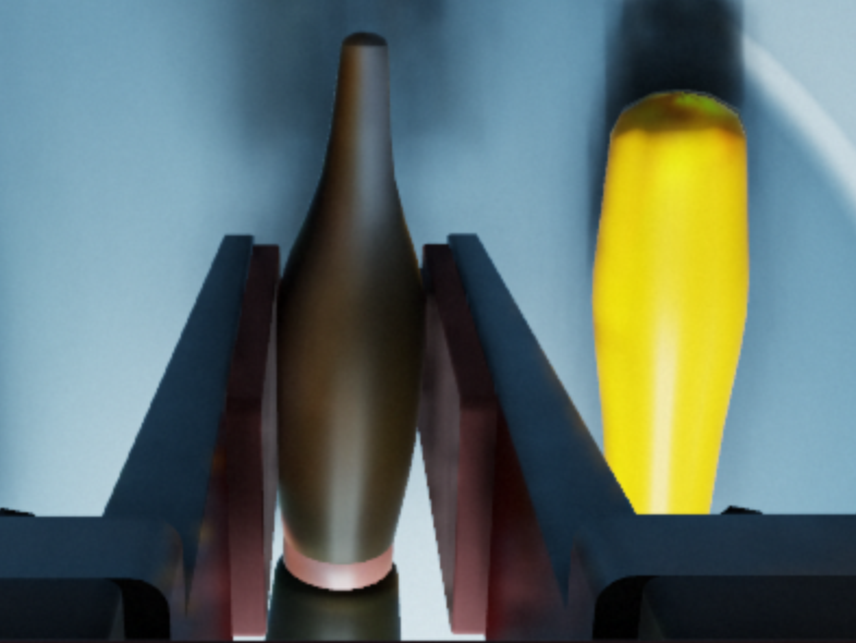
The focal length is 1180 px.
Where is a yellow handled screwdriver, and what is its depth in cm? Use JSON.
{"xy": [652, 258], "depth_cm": 14.3}
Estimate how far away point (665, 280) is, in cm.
14.3
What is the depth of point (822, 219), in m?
0.161
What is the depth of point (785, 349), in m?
0.167
